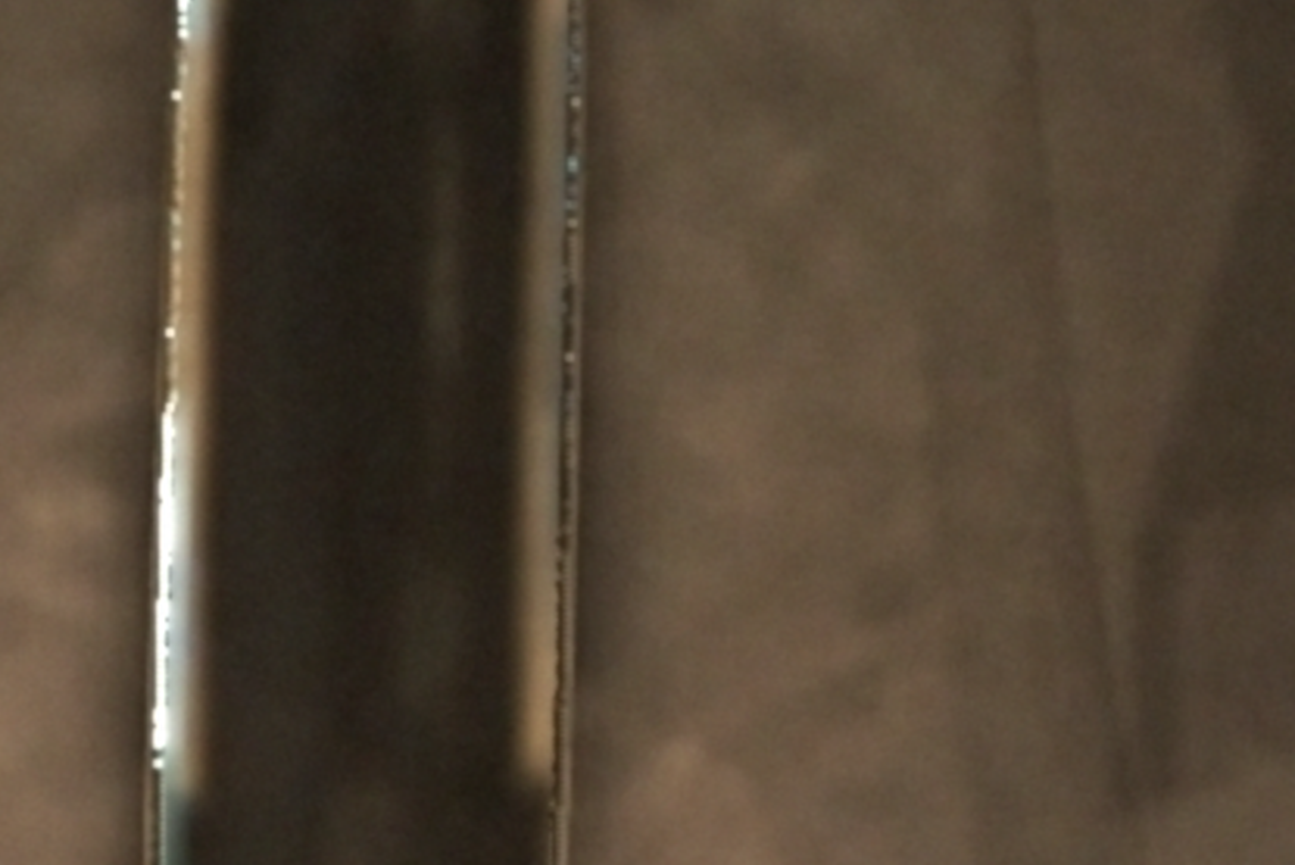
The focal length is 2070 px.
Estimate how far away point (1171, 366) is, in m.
0.083
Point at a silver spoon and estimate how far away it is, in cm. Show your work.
Pixel: (276, 751)
Edge pixels: (149, 550), (577, 561)
Size in pixels = √((577 - 149)² + (561 - 550)²) = 428 px
Actual size ≈ 1.6 cm
Depth = focal length · actual size / size in pixels = 2070 · 1.6 / 428 = 7.7 cm
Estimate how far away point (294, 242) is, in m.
0.078
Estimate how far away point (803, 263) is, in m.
0.082
